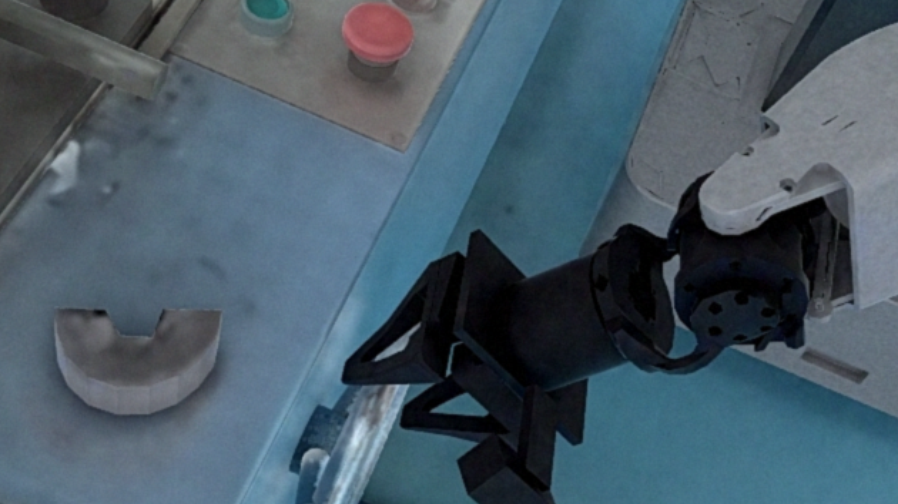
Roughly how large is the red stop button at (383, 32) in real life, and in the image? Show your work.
Real span ≈ 4.0 cm
Edges: (342, 32), (413, 32)
Apparent span = 413 - 342 = 71 px
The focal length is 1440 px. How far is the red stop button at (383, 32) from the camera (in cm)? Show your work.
Depth = focal length · real span / apparent span = 1440 · 4.0 / 71 = 81.1 cm
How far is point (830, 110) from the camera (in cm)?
66.7
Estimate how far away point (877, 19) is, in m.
1.489
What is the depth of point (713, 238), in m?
0.644
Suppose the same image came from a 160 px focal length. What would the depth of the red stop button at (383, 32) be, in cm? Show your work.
Depth = focal length · real span / apparent span = 160 · 4.0 / 71 = 9.0 cm
